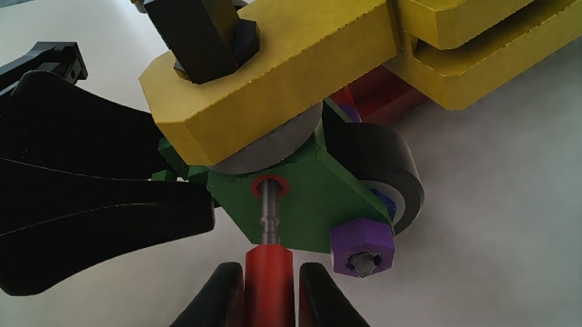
> From where the camera is, is the kingpin seen at 196,37 the more distant one compared to the purple-headed bolt seen at 366,259? (yes/no)
no
> Need depth of the gray round disc seen at 305,125 from the camera. (Unit: mm) Digits only.
132
> Along the viewing direction, how far away is the red gray rod seen at 277,289, in mm? Digits only.
109
> If I drew a straight line from the gray round disc seen at 305,125 to the red gray rod seen at 277,289, how long would it be, in mm? Digits only.
49
